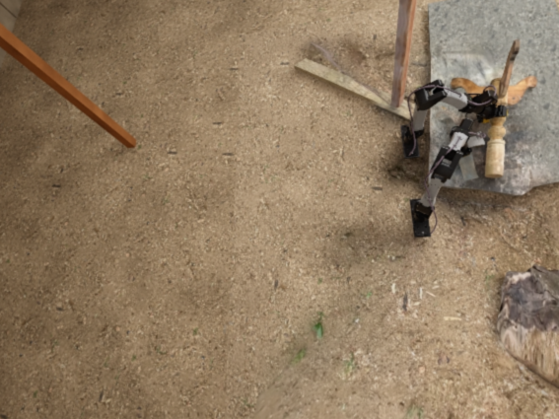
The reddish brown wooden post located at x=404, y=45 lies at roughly 170 cm from the camera.
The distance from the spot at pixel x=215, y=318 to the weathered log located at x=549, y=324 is 160 cm.
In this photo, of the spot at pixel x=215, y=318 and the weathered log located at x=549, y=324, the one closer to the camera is the weathered log located at x=549, y=324.
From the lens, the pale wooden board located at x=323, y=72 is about 234 cm away.
